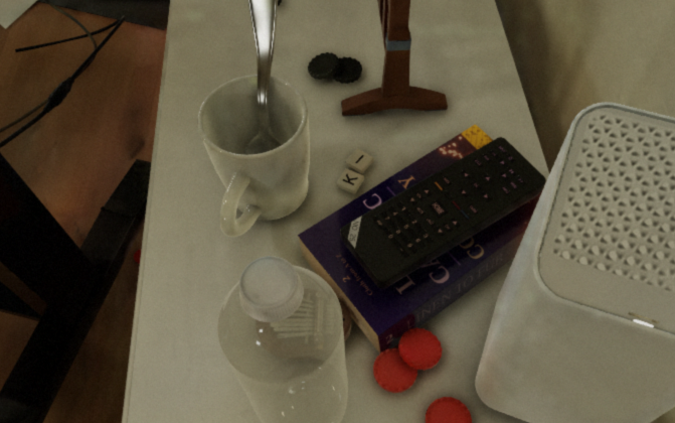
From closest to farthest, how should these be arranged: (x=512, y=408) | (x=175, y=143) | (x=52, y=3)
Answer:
(x=512, y=408) < (x=175, y=143) < (x=52, y=3)

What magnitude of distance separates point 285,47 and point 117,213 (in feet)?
2.003

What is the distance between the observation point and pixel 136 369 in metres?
0.452

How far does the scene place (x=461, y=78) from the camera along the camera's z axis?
1.978 feet

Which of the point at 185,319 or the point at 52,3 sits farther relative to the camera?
the point at 52,3

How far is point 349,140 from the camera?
564 mm

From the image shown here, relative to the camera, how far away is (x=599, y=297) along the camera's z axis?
0.871 feet

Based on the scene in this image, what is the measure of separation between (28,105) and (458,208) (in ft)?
4.301

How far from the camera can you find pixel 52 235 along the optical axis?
885 millimetres

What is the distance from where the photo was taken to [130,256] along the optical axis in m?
1.217

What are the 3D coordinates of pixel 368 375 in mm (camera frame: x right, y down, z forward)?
(23, 121, 443)

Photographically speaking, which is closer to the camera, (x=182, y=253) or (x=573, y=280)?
(x=573, y=280)

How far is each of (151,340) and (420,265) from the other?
21.3cm

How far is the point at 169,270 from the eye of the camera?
19.52 inches

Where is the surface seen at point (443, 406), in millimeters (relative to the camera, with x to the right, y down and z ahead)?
(75, 138, 424)

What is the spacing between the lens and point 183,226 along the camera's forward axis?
51.9cm

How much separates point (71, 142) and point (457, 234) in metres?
1.176

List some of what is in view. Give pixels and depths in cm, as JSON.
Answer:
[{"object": "white mug", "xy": [286, 166], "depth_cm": 45.4}, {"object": "brown game rack", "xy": [406, 96], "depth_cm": 56.1}, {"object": "white router box", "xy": [642, 187], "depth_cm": 27.9}]
